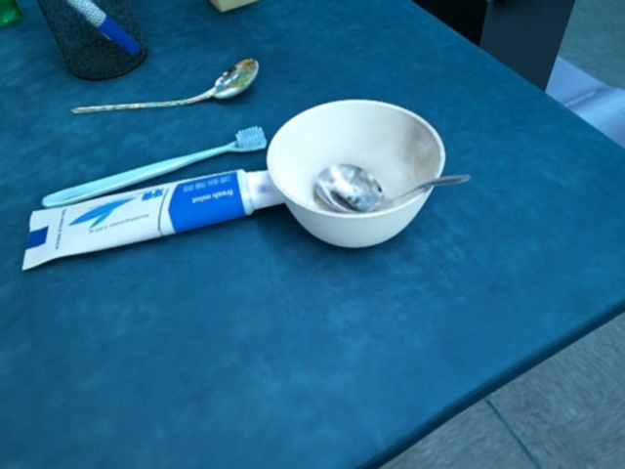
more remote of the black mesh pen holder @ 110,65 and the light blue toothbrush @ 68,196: The black mesh pen holder
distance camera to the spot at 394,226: 0.329 metres
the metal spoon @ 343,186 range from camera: 0.393 metres
